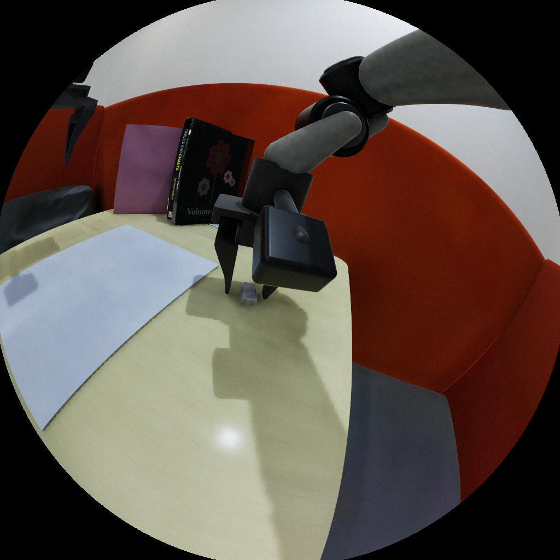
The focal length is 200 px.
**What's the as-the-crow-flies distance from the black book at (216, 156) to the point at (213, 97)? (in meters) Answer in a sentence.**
Taking depth into account, the black book at (216, 156) and the point at (213, 97) are 0.284 m apart.

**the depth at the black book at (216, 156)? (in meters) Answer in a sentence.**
The range from the camera to the black book at (216, 156) is 0.312 m.

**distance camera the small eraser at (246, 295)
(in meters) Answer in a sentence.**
The small eraser at (246, 295) sits 0.218 m from the camera.

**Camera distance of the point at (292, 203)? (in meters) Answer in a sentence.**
The distance between the lens and the point at (292, 203) is 0.128 m.

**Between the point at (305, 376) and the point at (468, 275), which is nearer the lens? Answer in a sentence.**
Of the point at (305, 376) and the point at (468, 275), the one nearer the lens is the point at (305, 376).

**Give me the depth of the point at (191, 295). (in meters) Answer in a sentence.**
The z-distance from the camera to the point at (191, 295) is 0.203 m.

